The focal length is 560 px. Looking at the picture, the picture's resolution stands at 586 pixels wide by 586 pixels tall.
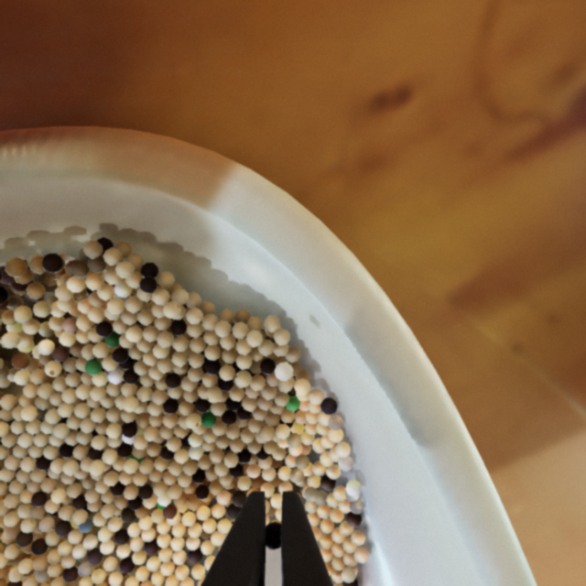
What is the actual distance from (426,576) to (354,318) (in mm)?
116

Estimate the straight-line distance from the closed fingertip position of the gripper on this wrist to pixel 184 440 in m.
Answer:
0.09

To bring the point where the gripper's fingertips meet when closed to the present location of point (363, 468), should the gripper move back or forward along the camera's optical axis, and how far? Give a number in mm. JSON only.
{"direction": "forward", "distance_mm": 74}

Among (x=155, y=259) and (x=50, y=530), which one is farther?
(x=50, y=530)

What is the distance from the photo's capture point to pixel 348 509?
0.21 meters

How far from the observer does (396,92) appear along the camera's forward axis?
18.7 cm

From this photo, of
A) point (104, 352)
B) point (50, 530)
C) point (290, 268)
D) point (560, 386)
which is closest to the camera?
point (290, 268)

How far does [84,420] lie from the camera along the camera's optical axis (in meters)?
0.20

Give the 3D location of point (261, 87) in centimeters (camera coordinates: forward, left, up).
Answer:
(18.2, 1.0, 6.7)

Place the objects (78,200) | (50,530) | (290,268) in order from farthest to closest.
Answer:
(50,530), (78,200), (290,268)

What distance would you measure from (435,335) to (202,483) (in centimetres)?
11.1

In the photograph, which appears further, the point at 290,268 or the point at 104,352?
the point at 104,352

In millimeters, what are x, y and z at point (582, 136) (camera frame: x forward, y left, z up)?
(201, -105, 56)

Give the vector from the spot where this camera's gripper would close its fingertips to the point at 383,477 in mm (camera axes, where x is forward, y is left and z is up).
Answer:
(65, -35, -14)

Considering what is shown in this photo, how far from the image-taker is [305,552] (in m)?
0.10

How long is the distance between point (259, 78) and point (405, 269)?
0.293ft

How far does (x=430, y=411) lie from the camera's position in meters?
0.12

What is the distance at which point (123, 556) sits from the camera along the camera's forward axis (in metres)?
0.22

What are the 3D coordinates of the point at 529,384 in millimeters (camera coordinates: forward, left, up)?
(249, -106, -41)

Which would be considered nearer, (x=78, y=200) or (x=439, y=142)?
(x=78, y=200)

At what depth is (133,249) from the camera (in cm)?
18.2

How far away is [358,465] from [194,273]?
0.09 meters

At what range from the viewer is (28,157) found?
0.13 m

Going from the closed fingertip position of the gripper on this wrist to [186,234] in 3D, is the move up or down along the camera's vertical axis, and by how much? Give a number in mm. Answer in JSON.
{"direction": "up", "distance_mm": 66}

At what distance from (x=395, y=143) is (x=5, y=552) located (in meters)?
0.21

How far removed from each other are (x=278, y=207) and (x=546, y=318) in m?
0.16

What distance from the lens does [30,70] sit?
17.2 centimetres
